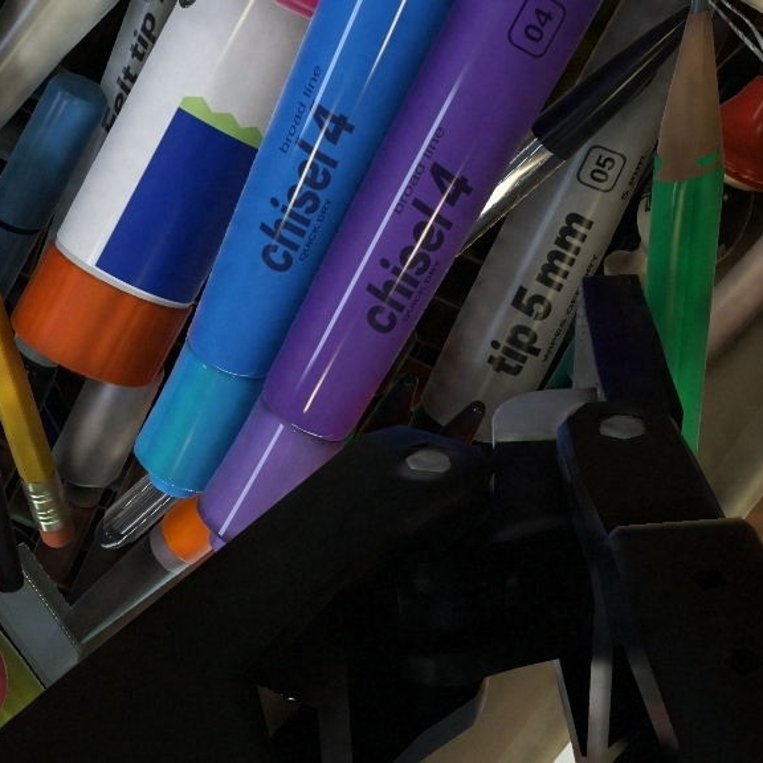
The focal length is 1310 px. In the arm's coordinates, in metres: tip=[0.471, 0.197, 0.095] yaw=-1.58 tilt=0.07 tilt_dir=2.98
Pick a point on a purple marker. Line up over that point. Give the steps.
Purple marker: at (435, 195)
Going straight down, the gripper lands at: (698, 326)
Gap right in the picture ≈ -0.034 m
Gap up in the picture ≈ 0.006 m
Picture right, in the arm's axes = (cos(yaw), sin(yaw)) = (cos(-1.58), sin(-1.58)) = (-0.009, -1.000)
Picture up, in the arm's axes = (-sin(yaw), cos(yaw)) = (1.000, -0.009)
Move = gap right × picture right + gap up × picture up = -0.034 × (-0.009, -1.000) + 0.006 × (1.000, -0.009) = (0.006, 0.034) m
Goal = tip + move = (0.471, 0.197) + (0.006, 0.034) = (0.477, 0.231) m
Length of the move = √(0.006² + 0.034²) = 0.035 m
Already lined up (within 0.02 m)? 0.035 ≥ 0.02, so no
